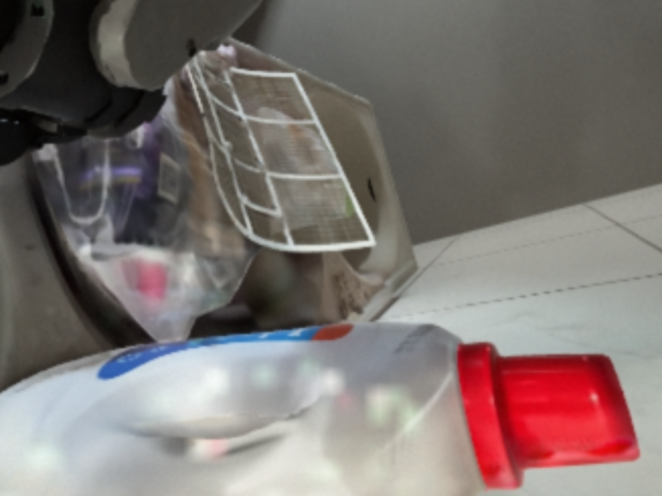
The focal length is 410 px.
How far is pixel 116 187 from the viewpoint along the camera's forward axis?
31.3 centimetres

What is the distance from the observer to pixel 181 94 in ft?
1.28

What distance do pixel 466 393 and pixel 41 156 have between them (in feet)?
1.07

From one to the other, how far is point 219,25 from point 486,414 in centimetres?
20.7

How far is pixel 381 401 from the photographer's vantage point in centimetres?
17.2

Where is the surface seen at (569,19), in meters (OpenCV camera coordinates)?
(0.888, -0.852, 1.528)

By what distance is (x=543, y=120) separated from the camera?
1617 mm

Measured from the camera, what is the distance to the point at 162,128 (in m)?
0.34

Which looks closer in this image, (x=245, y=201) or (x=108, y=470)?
(x=108, y=470)

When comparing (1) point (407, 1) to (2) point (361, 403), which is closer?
(2) point (361, 403)

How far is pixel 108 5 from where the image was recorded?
0.14 m

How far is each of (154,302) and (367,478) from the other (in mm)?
245

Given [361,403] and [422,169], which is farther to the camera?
[422,169]

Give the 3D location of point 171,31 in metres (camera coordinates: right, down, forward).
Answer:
(-0.062, -0.084, 0.155)

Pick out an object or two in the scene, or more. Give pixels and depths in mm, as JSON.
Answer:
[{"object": "white filter", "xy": [290, 177], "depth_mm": 472}]

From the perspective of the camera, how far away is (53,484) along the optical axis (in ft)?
0.60

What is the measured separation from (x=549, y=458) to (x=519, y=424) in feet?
0.06

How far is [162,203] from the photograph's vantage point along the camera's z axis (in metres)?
0.33
